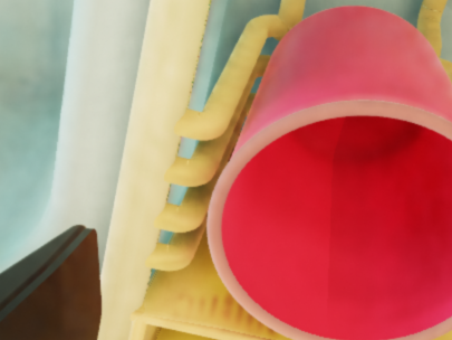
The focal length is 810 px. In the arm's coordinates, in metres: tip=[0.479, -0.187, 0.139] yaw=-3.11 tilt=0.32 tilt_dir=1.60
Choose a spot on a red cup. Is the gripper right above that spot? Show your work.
Red cup: at (372, 253)
Where the gripper would land: (347, 71)
Error right in the picture ≈ 0.004 m
Error up in the picture ≈ -0.021 m
Picture right, in the arm's axes = (cos(yaw), sin(yaw)) = (cos(-3.11), sin(-3.11)) = (-1.000, -0.032)
Picture up, in the arm's axes = (-sin(yaw), cos(yaw)) = (0.032, -1.000)
Move = error right × picture right + error up × picture up = 0.004 × (-1.000, -0.032) + (-0.021) × (0.032, -1.000) = (-0.005, 0.021) m
Target = tip + move = (0.479, -0.187) + (-0.005, 0.021) = (0.474, -0.166) m
Length of the move = √((-0.005)² + 0.021²) = 0.022 m
Lined up (within 0.02 m)? 0.022 ≥ 0.02, so no
